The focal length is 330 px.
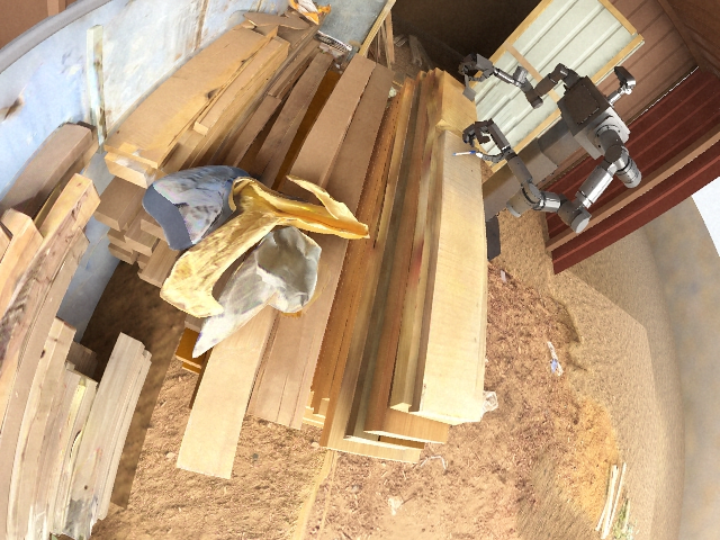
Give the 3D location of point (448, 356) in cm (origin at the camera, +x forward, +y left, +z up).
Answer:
(71.0, -19.8, -19.3)

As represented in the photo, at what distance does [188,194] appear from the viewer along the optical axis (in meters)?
0.800

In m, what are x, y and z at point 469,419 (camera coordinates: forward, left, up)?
(0.671, -0.248, -0.337)

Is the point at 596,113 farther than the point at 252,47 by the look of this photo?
No

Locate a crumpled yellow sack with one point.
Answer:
(201,268)

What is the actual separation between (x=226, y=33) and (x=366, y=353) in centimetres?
147.1

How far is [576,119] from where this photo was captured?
1.115 meters

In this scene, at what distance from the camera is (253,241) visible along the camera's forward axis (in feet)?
2.568

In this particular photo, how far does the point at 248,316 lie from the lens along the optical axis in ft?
2.505

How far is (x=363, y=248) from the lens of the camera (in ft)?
3.821

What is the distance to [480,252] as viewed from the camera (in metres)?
0.895

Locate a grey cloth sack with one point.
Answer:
[186, 194]

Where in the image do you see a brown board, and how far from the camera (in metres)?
(338, 426), 0.805 metres

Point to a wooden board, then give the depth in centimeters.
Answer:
[369,351], 85.0 centimeters

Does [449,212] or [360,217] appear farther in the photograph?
[360,217]

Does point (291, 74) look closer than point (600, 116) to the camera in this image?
No

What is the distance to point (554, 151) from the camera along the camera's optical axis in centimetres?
130.3

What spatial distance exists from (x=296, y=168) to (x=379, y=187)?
36.1 centimetres

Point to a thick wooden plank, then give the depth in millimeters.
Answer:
(465, 248), 871 millimeters

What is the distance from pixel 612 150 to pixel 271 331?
1319 mm

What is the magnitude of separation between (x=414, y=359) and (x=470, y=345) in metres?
0.151

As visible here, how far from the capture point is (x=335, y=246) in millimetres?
1177
